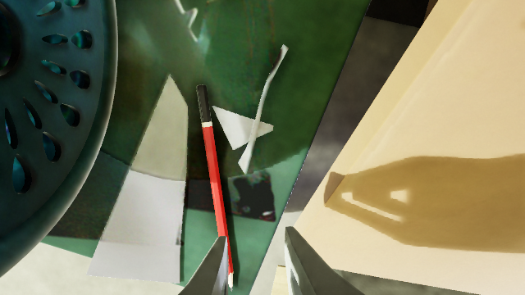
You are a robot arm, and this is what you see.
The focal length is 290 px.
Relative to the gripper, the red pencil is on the left.
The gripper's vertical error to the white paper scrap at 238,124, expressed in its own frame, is 1.0 cm up.
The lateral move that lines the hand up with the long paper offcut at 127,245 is 9.1 cm to the left.
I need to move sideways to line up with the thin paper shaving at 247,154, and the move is 0.3 cm to the left.
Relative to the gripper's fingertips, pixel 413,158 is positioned 7.1 cm to the right, 2.2 cm up and 2.4 cm forward.
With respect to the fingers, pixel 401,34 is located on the right.
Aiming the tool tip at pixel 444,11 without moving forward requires 6.3 cm to the right and 8.2 cm up.
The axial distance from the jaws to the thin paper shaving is 9.1 cm.
